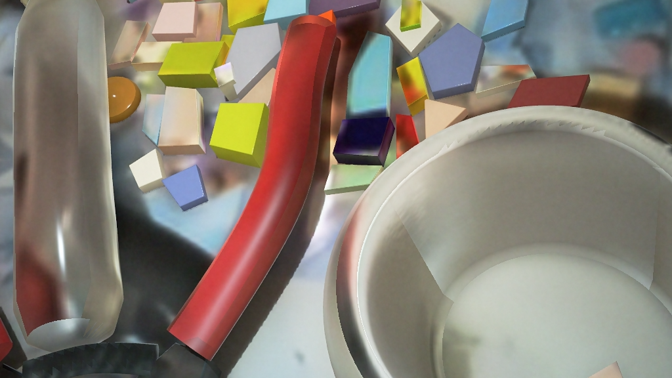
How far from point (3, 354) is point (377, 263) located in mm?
138

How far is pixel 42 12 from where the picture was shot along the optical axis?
43.5cm

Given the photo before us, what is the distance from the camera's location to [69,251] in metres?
0.40

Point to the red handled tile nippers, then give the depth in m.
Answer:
(216, 316), 0.385 m

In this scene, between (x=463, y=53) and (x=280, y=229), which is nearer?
(x=280, y=229)

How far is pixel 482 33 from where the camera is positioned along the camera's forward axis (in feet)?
1.37

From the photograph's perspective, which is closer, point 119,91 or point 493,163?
point 493,163

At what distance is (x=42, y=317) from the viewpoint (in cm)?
39.6

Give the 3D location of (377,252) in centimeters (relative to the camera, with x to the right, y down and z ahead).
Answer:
(1.0, 1.5, 32.6)

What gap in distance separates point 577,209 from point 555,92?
0.06 m

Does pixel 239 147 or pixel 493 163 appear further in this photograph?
pixel 239 147

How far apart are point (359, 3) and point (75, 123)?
0.312 feet

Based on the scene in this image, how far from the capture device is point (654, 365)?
35.7cm

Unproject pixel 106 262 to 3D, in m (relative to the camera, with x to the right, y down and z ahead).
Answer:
(-0.066, 0.021, 0.402)

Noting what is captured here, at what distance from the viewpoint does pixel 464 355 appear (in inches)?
14.58

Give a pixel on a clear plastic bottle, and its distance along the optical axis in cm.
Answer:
(69,42), 42.9 cm

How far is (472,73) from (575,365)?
98mm

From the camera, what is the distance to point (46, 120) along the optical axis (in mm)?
413

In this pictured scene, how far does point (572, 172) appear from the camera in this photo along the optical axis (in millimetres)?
335
